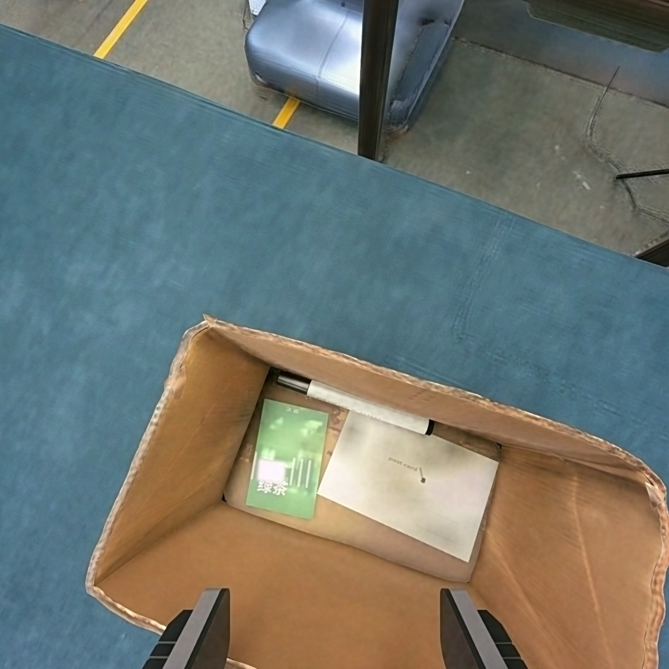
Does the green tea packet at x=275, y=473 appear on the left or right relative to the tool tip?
left

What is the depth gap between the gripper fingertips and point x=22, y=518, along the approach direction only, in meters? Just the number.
0.203

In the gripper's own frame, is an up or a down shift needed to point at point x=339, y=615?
down

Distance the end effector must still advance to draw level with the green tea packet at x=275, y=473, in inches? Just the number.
7.6

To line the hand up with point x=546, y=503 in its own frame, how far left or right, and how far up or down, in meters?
right: 0.139 and down: 0.021

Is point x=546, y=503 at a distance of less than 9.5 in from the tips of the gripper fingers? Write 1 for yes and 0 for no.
1

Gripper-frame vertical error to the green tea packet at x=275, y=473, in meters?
down: 0.033

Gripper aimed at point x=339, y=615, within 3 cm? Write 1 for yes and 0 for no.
0

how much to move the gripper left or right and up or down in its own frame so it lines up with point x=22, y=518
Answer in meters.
left: 0.285 and down: 0.078

